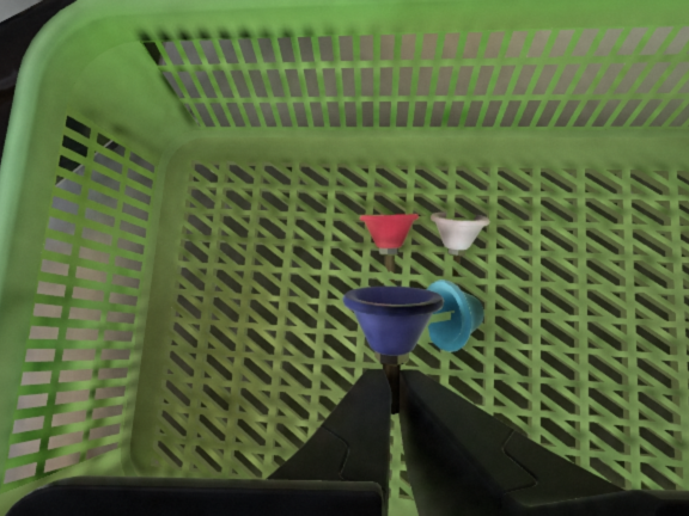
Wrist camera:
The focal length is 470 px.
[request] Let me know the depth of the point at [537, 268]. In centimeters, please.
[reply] 18.4
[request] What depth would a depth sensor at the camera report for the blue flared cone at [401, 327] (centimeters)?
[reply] 9.6
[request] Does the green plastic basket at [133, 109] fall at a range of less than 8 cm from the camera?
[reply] No.
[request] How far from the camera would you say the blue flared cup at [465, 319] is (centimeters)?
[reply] 16.3
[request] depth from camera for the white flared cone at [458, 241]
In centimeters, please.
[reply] 18.1
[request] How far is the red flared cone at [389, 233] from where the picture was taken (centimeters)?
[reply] 18.0
